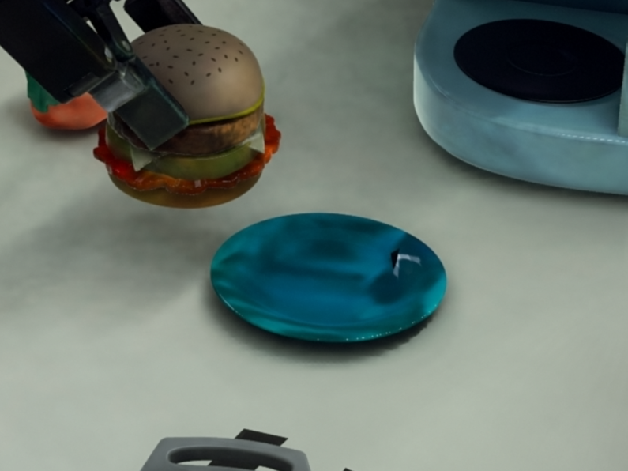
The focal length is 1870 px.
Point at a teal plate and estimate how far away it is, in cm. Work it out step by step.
Location: (322, 271)
Opposite edges: (210, 277), (446, 277)
Apparent size = 446 − 210 = 236 px
Real size ≈ 10.4 cm
Depth = focal length × real size ÷ apparent size = 1870 × 10.4 ÷ 236 = 82.4 cm
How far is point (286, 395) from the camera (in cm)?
76.8
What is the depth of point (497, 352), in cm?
79.1
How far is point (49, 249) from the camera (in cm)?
86.2
